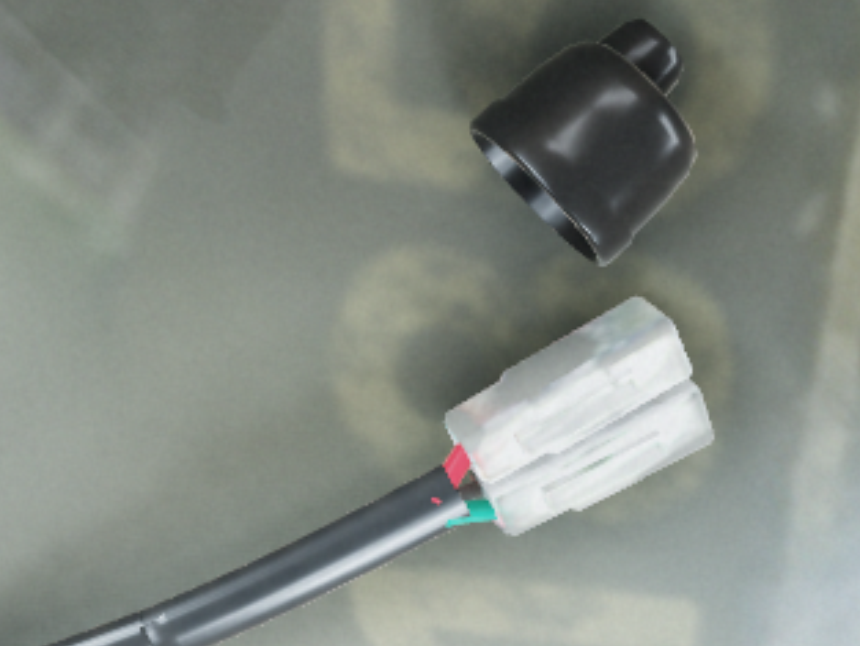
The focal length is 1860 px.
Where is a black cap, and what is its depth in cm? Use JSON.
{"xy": [592, 136], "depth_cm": 17.4}
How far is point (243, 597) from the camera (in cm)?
20.1
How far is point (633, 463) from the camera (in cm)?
19.8
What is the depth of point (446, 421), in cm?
20.0
